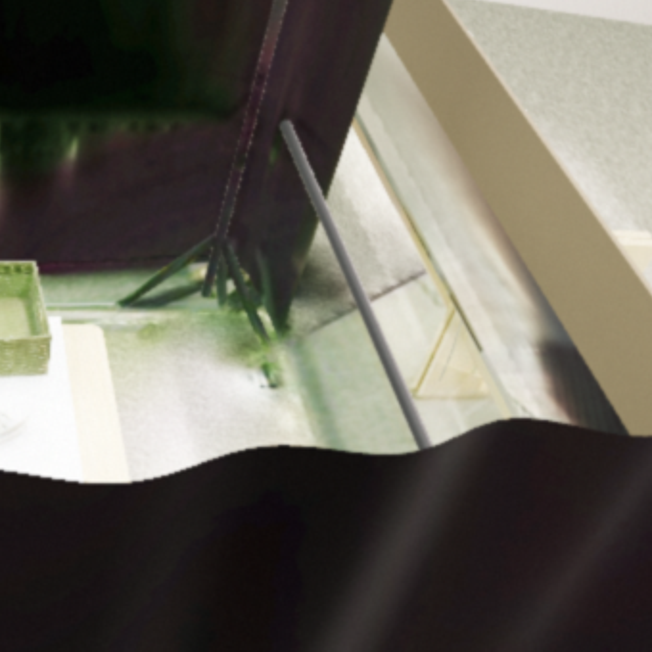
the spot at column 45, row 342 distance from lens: 2.31 meters
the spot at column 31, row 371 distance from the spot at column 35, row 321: 0.18 meters
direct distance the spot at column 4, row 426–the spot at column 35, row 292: 0.38 meters
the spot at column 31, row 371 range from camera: 2.35 meters
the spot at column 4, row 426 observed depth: 2.22 meters
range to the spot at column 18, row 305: 2.52 meters
